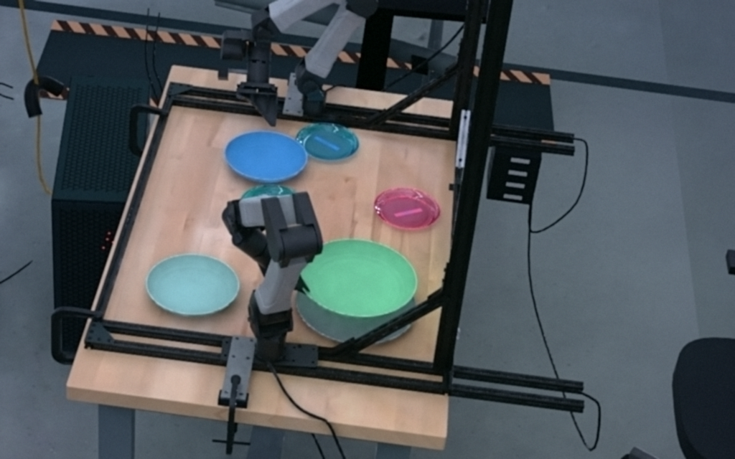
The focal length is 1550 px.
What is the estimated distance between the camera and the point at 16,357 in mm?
4327

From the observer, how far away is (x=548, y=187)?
521.4cm

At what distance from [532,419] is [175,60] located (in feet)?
6.67

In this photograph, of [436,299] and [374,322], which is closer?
[436,299]

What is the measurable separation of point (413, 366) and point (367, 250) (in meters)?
0.33

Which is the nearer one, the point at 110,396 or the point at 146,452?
the point at 110,396

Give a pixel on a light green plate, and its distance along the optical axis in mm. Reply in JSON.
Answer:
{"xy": [181, 277], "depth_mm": 3389}

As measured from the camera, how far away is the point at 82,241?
13.388ft

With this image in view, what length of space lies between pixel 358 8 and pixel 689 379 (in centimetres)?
122.0

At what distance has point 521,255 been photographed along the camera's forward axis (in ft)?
16.12

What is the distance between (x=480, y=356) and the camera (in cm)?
452.8

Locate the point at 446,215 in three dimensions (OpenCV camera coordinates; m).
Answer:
(0.186, -0.033, 3.674)

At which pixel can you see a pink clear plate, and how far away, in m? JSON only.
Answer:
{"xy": [409, 201], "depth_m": 3.697}

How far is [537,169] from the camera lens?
393.0 cm

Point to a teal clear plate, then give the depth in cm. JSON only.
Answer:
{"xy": [328, 148], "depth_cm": 383.2}

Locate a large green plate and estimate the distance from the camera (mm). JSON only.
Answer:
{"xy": [370, 274], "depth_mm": 3393}

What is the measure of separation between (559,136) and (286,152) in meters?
0.71

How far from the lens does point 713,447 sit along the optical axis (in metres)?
3.66

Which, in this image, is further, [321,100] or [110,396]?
[321,100]

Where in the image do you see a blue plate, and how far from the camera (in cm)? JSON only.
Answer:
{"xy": [280, 160], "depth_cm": 377.2}

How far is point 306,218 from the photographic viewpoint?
2931mm

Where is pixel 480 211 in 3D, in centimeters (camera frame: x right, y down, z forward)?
(36.9, -6.0, 507.3)
